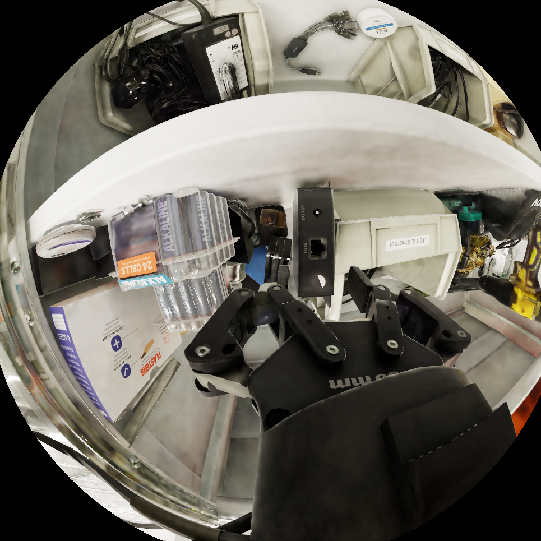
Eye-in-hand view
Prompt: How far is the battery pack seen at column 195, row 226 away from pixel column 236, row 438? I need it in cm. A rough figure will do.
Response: 42 centimetres.

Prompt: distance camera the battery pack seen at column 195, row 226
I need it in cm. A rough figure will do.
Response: 10 centimetres.

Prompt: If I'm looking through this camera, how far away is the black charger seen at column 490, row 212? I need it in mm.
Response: 158 millimetres.

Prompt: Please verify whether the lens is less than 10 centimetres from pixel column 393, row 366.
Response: Yes.

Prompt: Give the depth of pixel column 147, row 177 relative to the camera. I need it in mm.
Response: 65 millimetres.

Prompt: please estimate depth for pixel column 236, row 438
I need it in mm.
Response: 307 millimetres.

